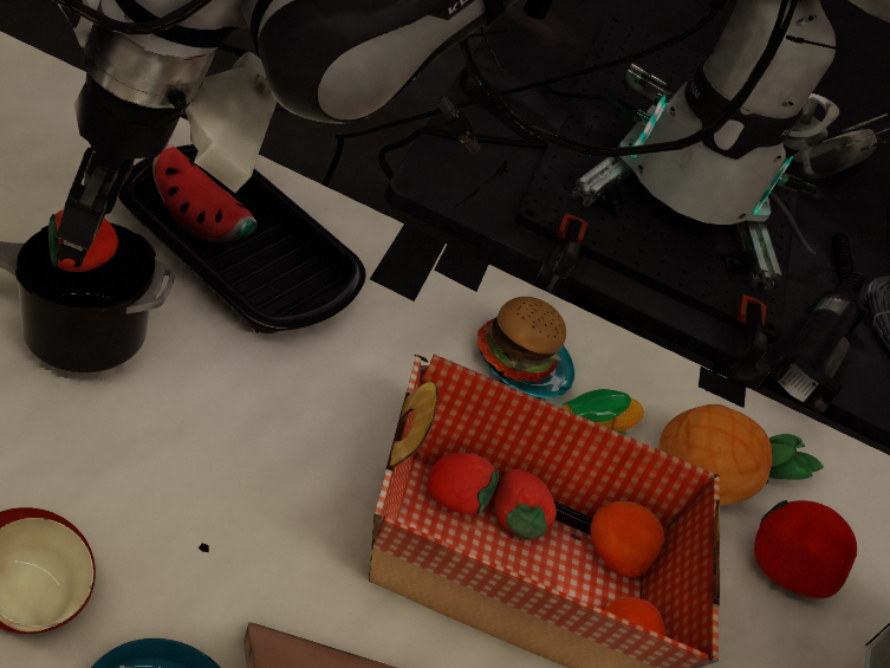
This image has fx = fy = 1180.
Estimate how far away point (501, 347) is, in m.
1.112
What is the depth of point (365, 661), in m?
0.856
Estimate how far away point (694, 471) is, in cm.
96.6
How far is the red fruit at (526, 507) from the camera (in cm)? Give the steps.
True size ≈ 5.3 cm
Edge pixels: (501, 481), (548, 529)
Size in the image = √((548 - 501)² + (529 - 481)²) = 67 px
Depth = focal length · true size / size in the image = 1180 · 5.3 / 67 = 93.3 cm
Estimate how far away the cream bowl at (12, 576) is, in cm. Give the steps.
True size ≈ 7.7 cm
Edge pixels: (10, 522), (60, 622)
Size in the image = √((60 - 10)² + (622 - 522)²) = 112 px
Depth = focal length · true size / size in the image = 1180 · 7.7 / 112 = 81.1 cm
